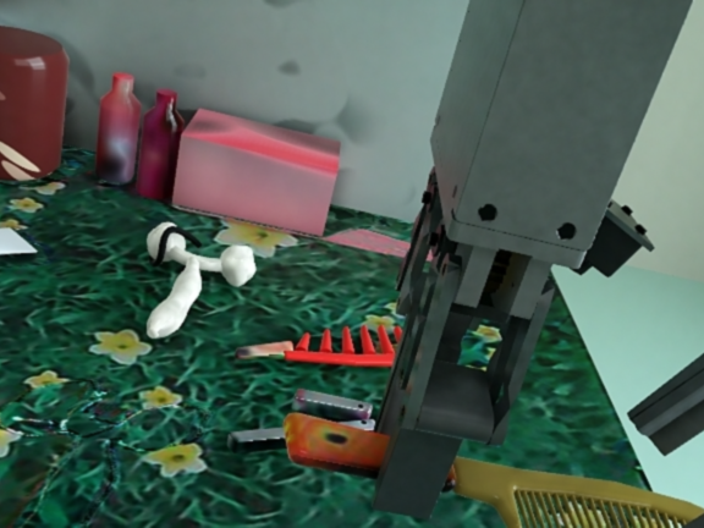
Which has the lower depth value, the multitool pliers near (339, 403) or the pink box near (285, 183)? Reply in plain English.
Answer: Looks like the multitool pliers.
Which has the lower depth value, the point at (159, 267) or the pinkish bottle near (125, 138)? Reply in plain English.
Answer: Looks like the point at (159, 267).
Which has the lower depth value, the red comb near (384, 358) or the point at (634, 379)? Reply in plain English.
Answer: Looks like the red comb near (384, 358).
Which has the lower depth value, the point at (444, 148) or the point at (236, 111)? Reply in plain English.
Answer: Looks like the point at (444, 148).
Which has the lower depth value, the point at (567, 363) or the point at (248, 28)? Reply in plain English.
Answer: Looks like the point at (567, 363).
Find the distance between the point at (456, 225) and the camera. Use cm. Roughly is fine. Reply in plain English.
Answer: Looks like 21 cm.
